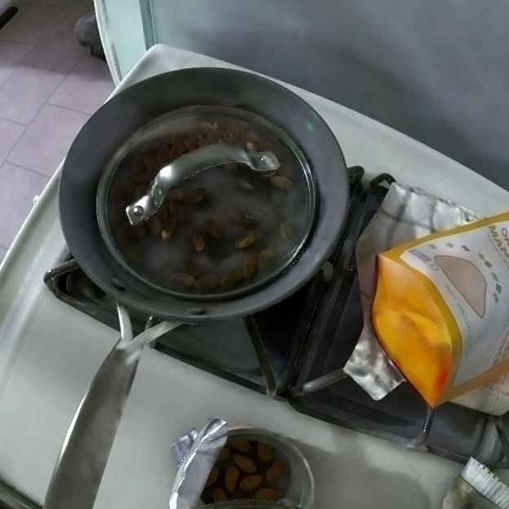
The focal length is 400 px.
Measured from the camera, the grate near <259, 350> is 28.1 centimeters away.
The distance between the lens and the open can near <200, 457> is 23.1 centimeters.
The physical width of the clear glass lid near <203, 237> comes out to 16.8 centimeters.
